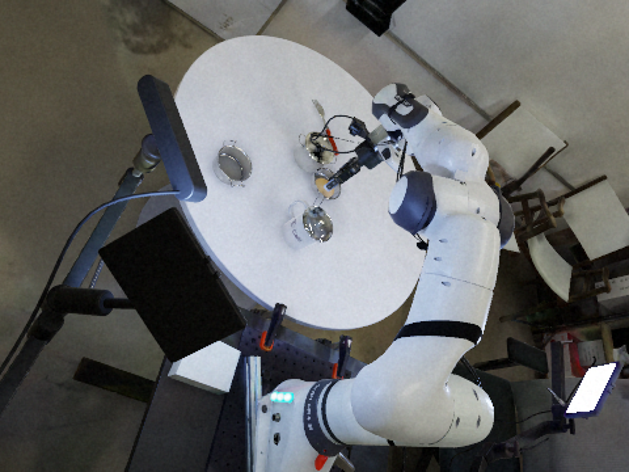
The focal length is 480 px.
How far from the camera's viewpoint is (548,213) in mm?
2530

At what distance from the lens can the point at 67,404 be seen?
1.45 m

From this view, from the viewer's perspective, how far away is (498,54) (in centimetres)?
227.1

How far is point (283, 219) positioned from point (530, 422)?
1.36 m

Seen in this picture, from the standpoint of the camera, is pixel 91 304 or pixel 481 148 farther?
pixel 481 148

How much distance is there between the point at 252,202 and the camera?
120.8 cm

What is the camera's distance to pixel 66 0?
1904 millimetres

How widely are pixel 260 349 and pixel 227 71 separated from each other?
2.485 ft

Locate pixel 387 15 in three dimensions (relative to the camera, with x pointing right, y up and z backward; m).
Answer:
(0.324, 0.990, -2.165)

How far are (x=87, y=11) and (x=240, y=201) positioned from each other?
1364 mm

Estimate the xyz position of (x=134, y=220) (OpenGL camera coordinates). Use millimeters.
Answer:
(-677, 57, -1776)

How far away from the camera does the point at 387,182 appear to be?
157.7 centimetres

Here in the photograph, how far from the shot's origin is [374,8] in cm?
213.0

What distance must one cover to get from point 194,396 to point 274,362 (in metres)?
0.19

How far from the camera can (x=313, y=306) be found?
122.0 centimetres

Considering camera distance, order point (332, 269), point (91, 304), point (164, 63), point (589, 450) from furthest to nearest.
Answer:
1. point (164, 63)
2. point (589, 450)
3. point (332, 269)
4. point (91, 304)

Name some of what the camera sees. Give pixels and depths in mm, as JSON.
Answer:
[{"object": "chair", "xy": [554, 281], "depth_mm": 2774}, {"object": "low steel pot", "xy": [233, 164], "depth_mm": 1211}]

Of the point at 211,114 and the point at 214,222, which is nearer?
the point at 214,222
